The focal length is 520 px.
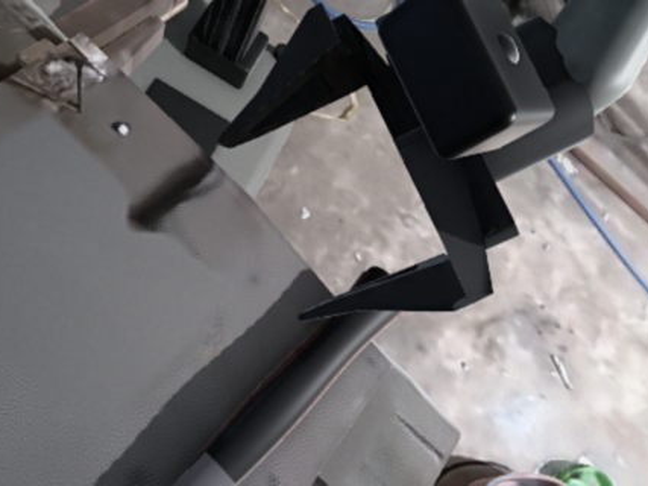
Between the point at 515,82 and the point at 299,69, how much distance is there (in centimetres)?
10.9

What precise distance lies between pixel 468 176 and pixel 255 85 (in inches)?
47.04

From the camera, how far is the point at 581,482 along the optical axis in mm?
1567

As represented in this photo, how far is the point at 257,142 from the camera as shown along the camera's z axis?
127.2 centimetres

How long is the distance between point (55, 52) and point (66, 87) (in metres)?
0.026

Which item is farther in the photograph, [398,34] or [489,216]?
[489,216]

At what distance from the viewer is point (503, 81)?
124 millimetres

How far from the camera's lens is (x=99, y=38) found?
44.6cm

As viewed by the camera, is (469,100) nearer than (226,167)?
Yes

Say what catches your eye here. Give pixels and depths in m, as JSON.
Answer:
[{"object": "ball peen hammer", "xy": [231, 454], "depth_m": 0.296}]

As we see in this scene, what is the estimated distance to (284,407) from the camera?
31.3 centimetres

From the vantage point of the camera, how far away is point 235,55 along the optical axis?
1178mm

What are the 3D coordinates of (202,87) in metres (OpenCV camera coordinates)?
(-0.293, -0.375, 1.253)

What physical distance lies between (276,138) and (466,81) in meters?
1.205

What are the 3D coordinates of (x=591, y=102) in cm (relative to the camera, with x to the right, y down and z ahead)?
(10.1, -5.3, 19.8)

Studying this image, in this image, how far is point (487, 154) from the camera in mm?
207

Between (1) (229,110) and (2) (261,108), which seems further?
(1) (229,110)

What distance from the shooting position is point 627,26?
185 mm
